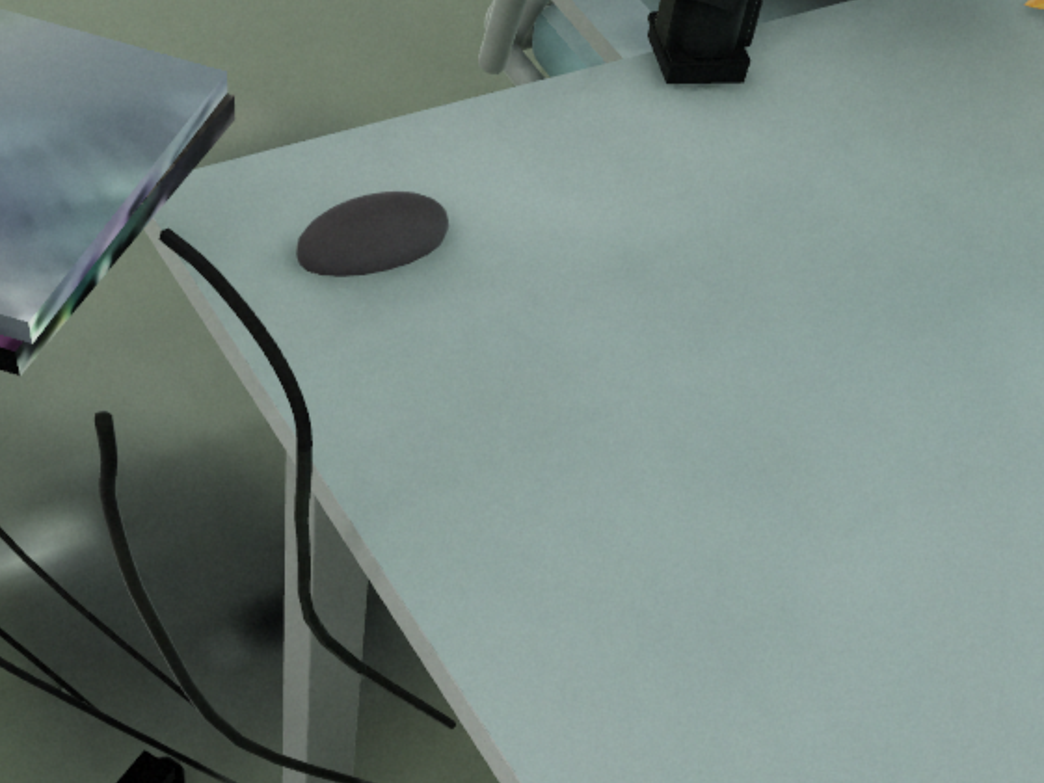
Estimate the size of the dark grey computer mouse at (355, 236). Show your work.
Physical size ≈ 10.0 cm
Endpoints: (295, 248), (448, 218)
Apparent size = √((448 - 295)² + (248 - 218)²) = 156 px
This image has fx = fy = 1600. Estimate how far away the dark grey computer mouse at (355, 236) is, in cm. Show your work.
Depth = focal length × physical size / apparent size = 1600 × 10.0 / 156 = 102.6 cm
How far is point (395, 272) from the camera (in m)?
1.013
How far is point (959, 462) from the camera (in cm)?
98.1
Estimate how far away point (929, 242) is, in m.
1.112
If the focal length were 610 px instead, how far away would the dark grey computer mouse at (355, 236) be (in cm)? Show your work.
Depth = focal length × physical size / apparent size = 610 × 10.0 / 156 = 39.1 cm
